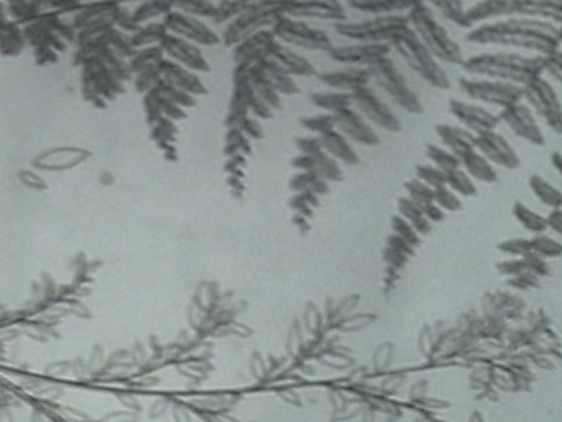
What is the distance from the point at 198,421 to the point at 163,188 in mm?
41

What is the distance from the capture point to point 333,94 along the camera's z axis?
190 millimetres

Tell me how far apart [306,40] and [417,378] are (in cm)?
6.1

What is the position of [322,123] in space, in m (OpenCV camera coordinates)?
(0.007, -0.015, 0.191)

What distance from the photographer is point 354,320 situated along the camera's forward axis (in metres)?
0.19

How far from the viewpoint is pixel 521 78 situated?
19.3cm

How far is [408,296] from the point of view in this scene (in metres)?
0.19

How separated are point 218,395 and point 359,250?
0.114ft

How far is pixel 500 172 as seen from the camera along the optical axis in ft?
0.63

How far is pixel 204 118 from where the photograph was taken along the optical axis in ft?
0.62

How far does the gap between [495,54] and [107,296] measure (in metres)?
0.08

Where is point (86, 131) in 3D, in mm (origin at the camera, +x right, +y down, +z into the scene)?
(-33, -14, 188)

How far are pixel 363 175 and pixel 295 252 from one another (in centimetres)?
1.7

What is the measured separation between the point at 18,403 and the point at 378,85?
83 mm

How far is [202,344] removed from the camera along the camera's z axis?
0.628 feet

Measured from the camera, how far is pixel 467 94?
7.56 inches

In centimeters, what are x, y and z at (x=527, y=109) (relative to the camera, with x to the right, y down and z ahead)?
(4.1, -1.7, 19.3)

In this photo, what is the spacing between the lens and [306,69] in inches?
7.48
